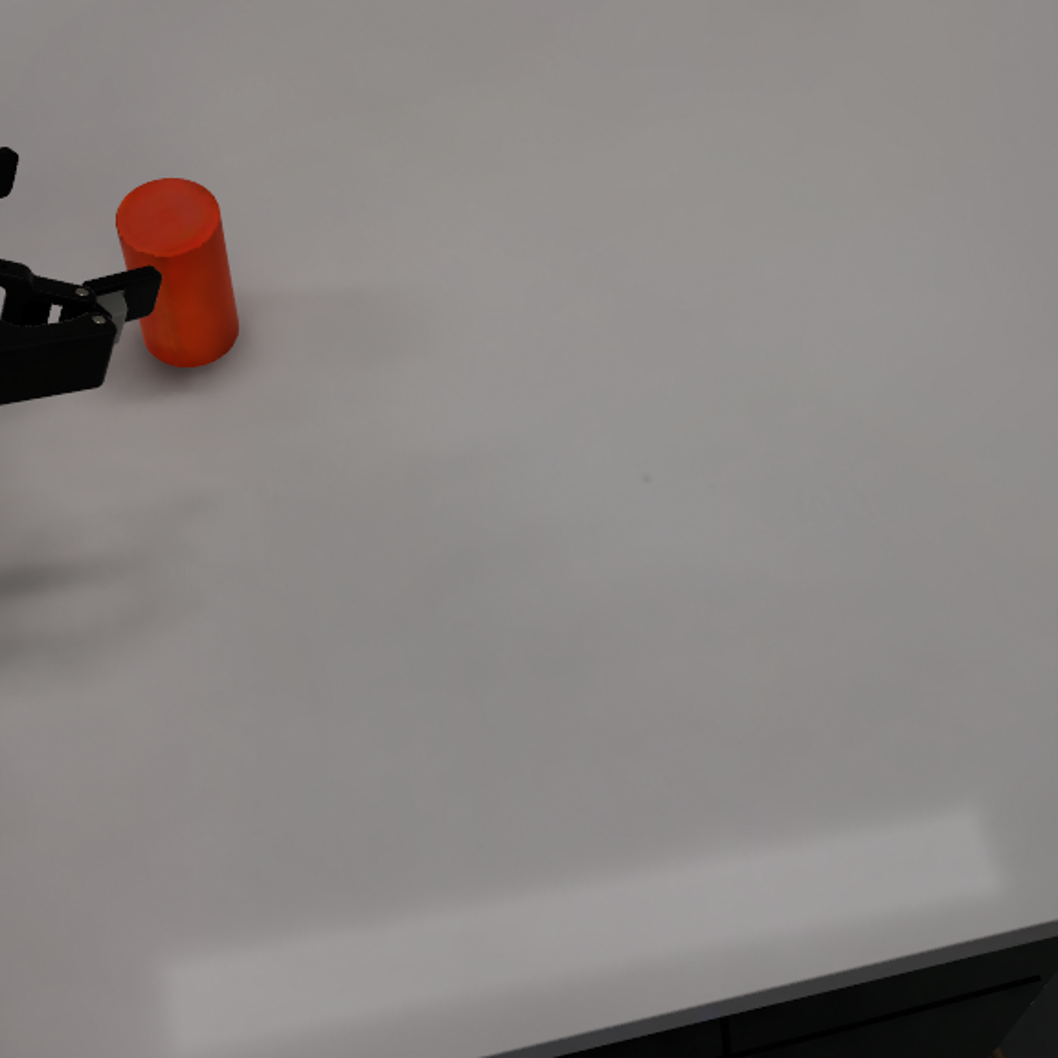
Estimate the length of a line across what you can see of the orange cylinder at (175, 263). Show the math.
True size ≈ 9.1 cm
Edge pixels: (161, 178), (193, 367)
Size in pixels = √((193 − 161)² + (367 − 178)²) = 192 px
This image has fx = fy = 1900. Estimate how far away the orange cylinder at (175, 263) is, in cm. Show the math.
Depth = focal length × true size ÷ size in pixels = 1900 × 9.1 ÷ 192 = 90.1 cm
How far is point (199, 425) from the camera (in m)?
0.87
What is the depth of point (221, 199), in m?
0.94
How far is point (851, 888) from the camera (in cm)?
76.2
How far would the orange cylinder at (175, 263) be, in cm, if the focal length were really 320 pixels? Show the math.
Depth = focal length × true size ÷ size in pixels = 320 × 9.1 ÷ 192 = 15.2 cm
